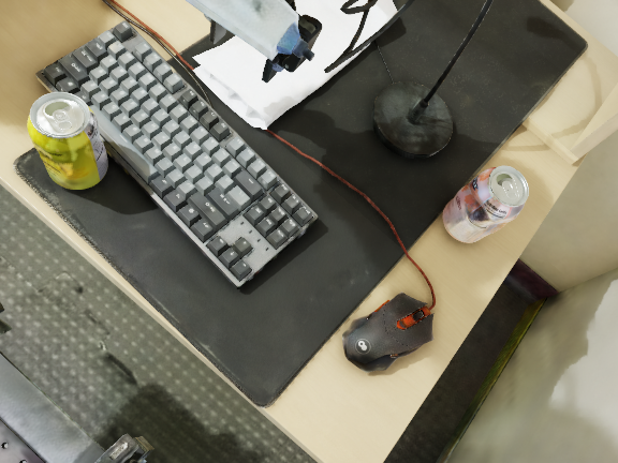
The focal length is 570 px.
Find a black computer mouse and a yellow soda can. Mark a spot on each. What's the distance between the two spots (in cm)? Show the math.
Black computer mouse: pixel (395, 340), depth ≈ 66.3 cm
Yellow soda can: pixel (68, 121), depth ≈ 56.7 cm
Offset across the image ≈ 40.7 cm
Depth offset = 66.3 - 56.7 = 9.6 cm
Total distance = √(offset across the image² + depth offset²) = √(40.7² + 9.6²) = 41.8 cm
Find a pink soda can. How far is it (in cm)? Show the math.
Position in the image: (479, 218)
Edge pixels: (448, 231), (524, 176)
Span in the image = √((524 - 448)² + (231 - 176)²) = 94 px
Actual span ≈ 12.4 cm
Depth = focal length × actual span / span in the image = 570 × 12.4 / 94 = 75.2 cm
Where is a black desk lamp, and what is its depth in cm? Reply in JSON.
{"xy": [426, 123], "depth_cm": 81.0}
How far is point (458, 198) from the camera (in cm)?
74.4
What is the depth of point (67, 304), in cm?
134.6
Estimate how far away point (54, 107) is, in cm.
61.0
